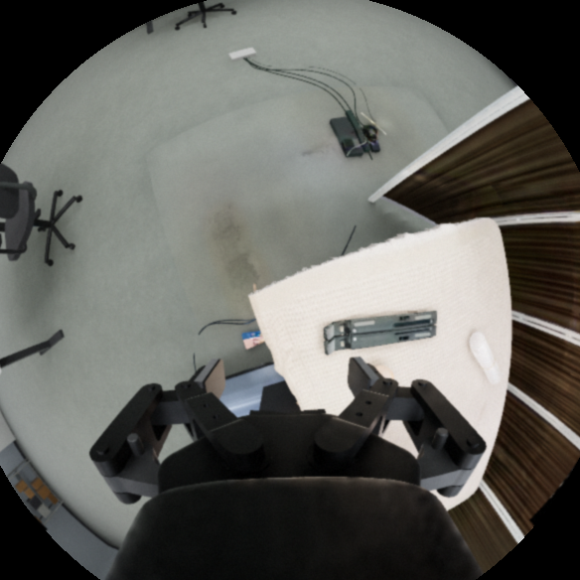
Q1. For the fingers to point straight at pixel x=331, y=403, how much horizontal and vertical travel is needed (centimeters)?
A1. Right 10.6 cm and down 22.5 cm

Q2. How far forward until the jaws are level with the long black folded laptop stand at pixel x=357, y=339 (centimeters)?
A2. 27.8 cm

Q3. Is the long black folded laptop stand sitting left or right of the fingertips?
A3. Right

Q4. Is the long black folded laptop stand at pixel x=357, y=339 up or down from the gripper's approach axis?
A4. Down

